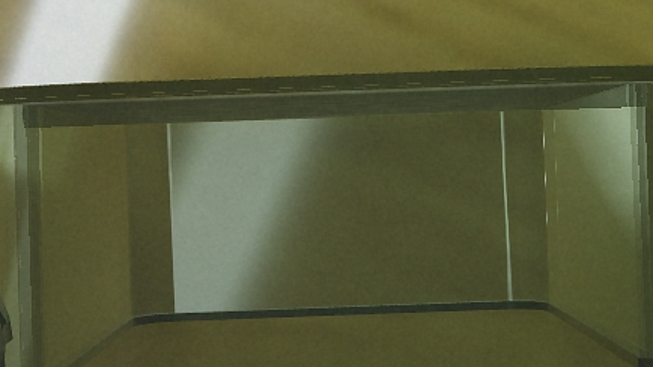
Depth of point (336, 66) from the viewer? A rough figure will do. Somewhere near 17 cm.
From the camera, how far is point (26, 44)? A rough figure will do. 17 cm.
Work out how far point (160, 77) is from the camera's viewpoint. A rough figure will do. Depth: 17 cm.
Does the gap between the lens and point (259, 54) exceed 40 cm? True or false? False.
